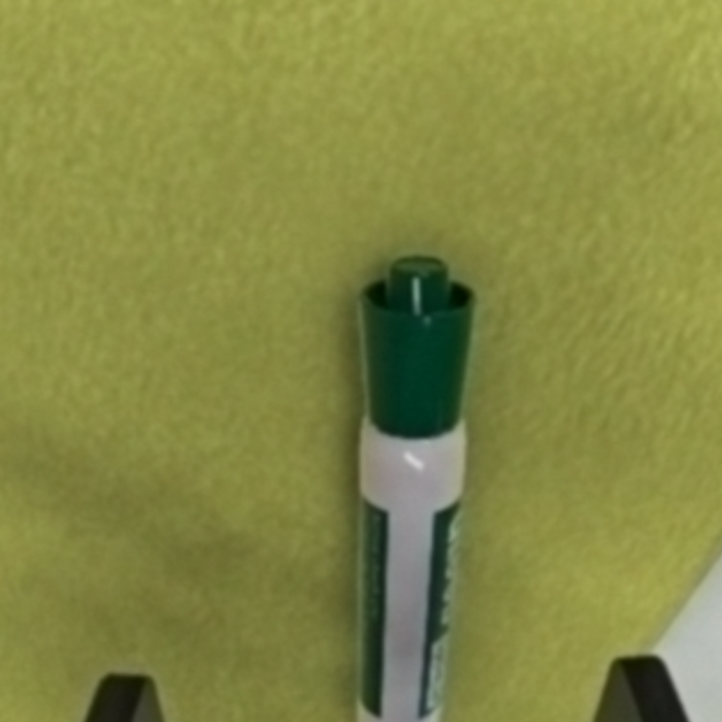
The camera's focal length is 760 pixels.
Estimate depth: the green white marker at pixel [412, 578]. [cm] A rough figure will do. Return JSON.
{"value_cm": 14}
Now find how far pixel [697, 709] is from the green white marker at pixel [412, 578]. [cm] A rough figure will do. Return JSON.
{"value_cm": 12}
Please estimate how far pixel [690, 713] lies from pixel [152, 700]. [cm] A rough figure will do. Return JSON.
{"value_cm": 17}
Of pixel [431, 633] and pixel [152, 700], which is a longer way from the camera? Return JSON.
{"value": "pixel [431, 633]"}
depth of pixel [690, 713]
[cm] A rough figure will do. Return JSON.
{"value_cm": 19}
